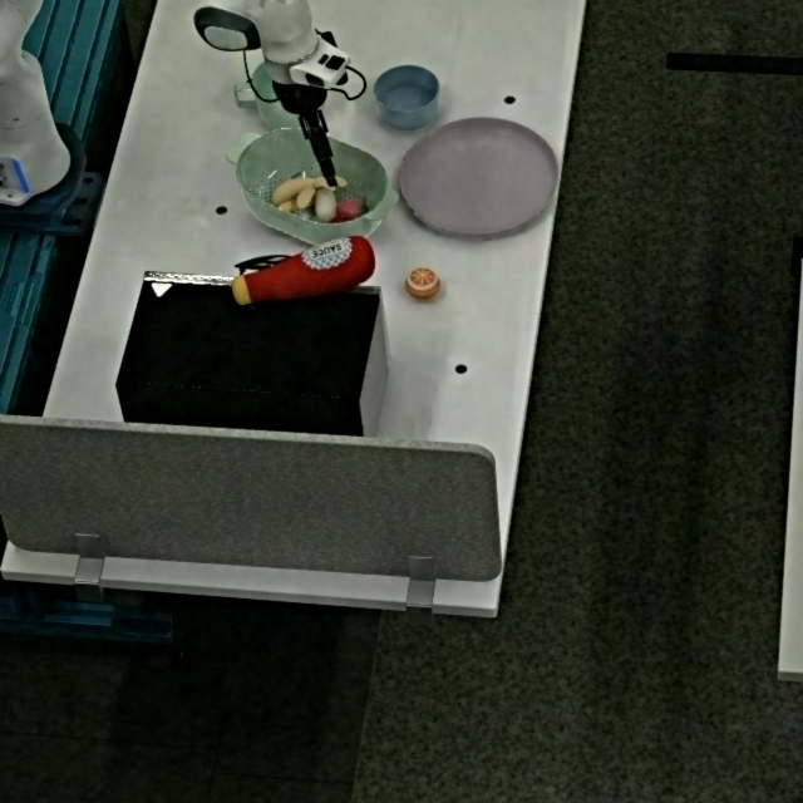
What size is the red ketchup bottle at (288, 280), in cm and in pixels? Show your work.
Actual span: about 22.2 cm
Edge pixels: (236, 298), (373, 253)
Span in pixels = sqrt((373 - 236)^2 + (298 - 253)^2) = 144 px
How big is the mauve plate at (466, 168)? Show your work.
Actual span: about 26.9 cm
Edge pixels: (398, 177), (559, 177)
Span in pixels = 559 - 398 = 161 px
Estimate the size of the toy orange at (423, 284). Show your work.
Actual span: about 5.6 cm
Edge pixels: (405, 284), (440, 284)
Span in pixels = 440 - 405 = 35 px
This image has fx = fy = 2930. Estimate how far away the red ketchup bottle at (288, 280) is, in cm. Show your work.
Depth = focal length * actual span / span in pixels = 2930 * 22.2 / 144 = 451.7 cm
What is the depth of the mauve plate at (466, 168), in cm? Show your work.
Depth = focal length * actual span / span in pixels = 2930 * 26.9 / 161 = 489.5 cm
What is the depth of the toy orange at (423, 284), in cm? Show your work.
Depth = focal length * actual span / span in pixels = 2930 * 5.6 / 35 = 468.8 cm
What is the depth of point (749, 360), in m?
5.385
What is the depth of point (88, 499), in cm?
436.2
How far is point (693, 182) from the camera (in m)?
5.677
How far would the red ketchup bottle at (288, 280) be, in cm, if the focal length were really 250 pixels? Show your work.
Depth = focal length * actual span / span in pixels = 250 * 22.2 / 144 = 38.5 cm
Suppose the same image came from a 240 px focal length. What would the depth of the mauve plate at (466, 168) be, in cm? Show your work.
Depth = focal length * actual span / span in pixels = 240 * 26.9 / 161 = 40.1 cm
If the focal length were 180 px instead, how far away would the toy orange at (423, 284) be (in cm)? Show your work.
Depth = focal length * actual span / span in pixels = 180 * 5.6 / 35 = 28.8 cm
